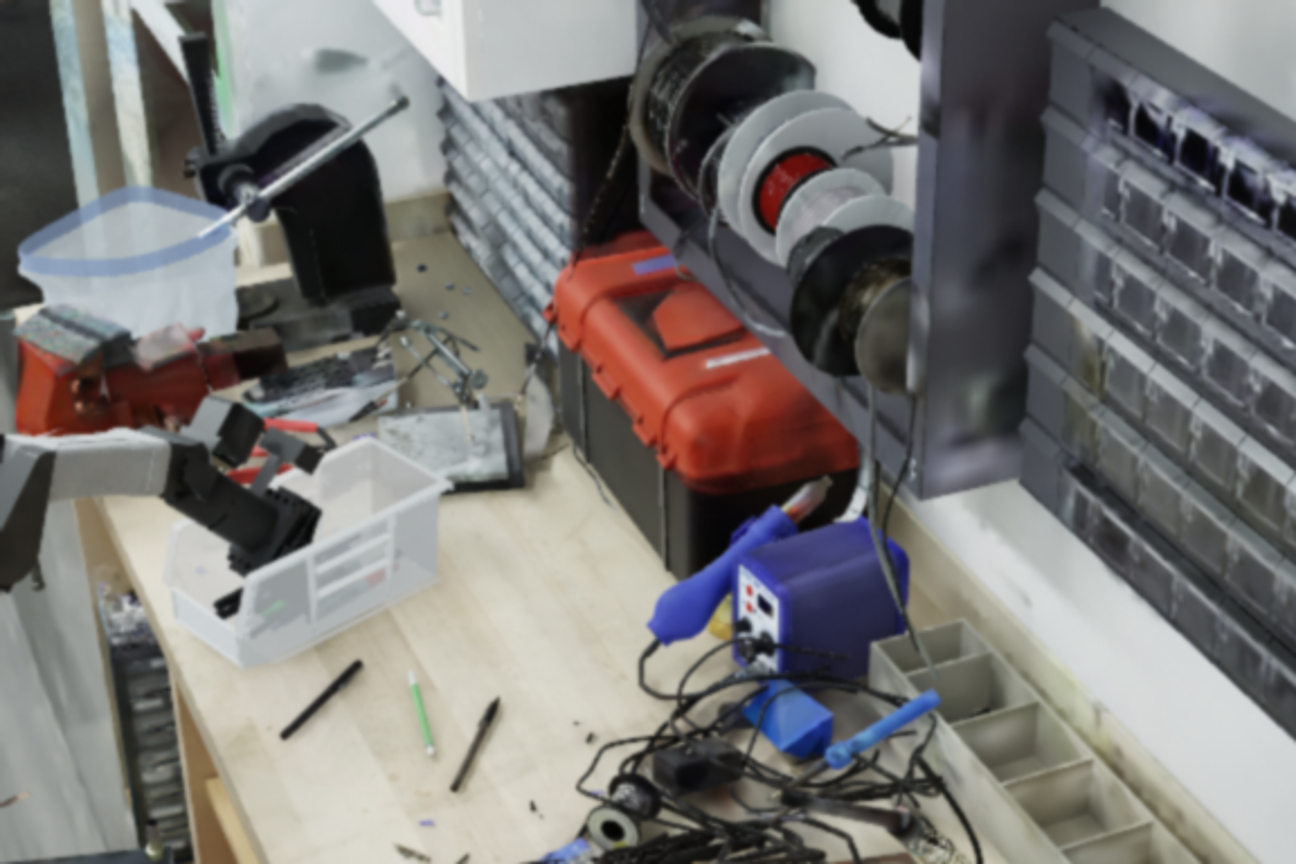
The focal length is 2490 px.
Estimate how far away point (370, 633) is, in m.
2.612
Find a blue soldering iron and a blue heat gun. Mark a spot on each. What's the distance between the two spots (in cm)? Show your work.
Blue soldering iron: pixel (840, 750), depth ≈ 236.3 cm
Blue heat gun: pixel (676, 613), depth ≈ 252.5 cm
Offset across the image ≈ 19.9 cm
Depth offset = 252.5 − 236.3 = 16.2 cm
Straight-line distance = √(offset across the image² + depth offset²) = √(19.9² + 16.2²) = 25.7 cm
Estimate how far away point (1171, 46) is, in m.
2.031
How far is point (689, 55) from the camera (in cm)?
266.3
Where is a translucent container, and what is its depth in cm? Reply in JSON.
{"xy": [390, 514], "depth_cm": 259.0}
